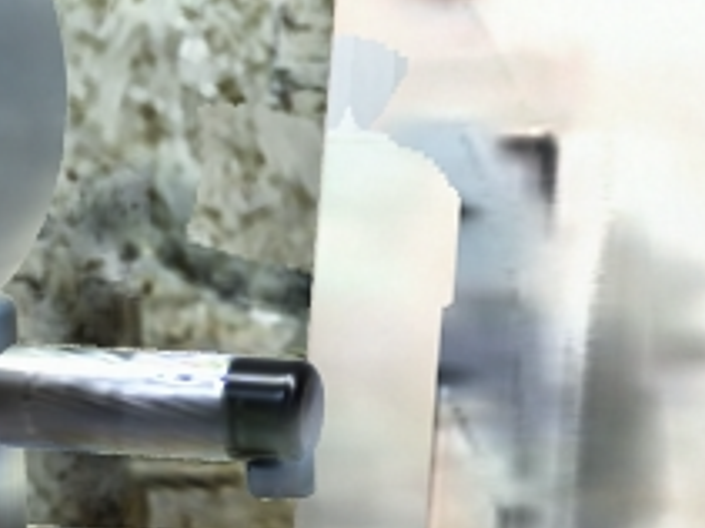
**Question:** How far is the spot at pixel (148, 48) from the spot at pixel (35, 202) in feet?
**Answer:** 3 ft.

**Question:** Estimate depth: the spot at pixel (35, 202). (Unit: feet)
**Answer:** 3 ft.

**Question:** The spot at pixel (506, 282) — depth in feet?
**Answer:** 6 ft.

